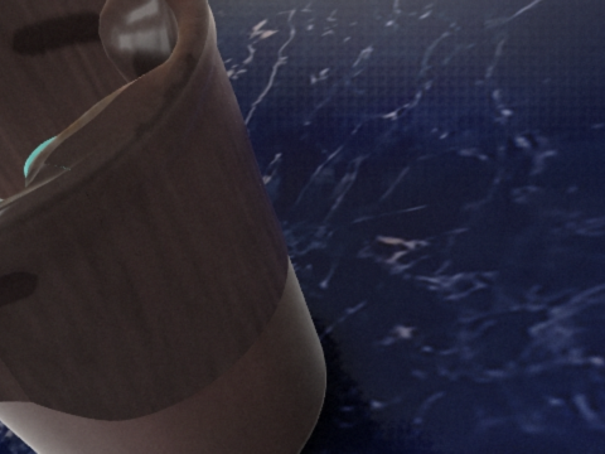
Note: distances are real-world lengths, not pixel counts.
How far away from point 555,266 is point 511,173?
0.283 feet

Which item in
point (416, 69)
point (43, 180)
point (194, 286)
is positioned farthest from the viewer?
point (416, 69)

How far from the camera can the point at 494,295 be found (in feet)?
1.990

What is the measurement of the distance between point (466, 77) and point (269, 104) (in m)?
0.153

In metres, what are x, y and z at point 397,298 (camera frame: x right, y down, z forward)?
(0.056, 0.042, 0.629)

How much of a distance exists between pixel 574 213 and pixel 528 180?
0.042 metres

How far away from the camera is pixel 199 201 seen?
436 mm

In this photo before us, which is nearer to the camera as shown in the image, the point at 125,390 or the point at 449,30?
the point at 125,390

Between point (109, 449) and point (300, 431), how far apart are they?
11.0cm

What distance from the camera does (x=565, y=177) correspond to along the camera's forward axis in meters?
0.653

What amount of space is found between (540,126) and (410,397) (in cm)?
21.8

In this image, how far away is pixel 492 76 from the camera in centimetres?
74.4

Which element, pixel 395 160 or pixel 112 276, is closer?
pixel 112 276

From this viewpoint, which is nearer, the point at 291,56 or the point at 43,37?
the point at 43,37

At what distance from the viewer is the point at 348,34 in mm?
839

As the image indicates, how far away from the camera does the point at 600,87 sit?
699mm

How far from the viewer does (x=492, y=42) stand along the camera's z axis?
771 mm

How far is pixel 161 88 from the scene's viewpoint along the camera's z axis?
15.91 inches

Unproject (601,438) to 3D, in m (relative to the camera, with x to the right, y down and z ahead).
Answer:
(0.147, 0.104, 0.522)

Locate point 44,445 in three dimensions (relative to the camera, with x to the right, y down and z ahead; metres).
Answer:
(-0.124, 0.105, 0.506)

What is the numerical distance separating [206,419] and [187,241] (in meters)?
0.105

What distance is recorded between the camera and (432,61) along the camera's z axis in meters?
0.779

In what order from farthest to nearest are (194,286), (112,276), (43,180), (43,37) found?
(43,37), (194,286), (112,276), (43,180)
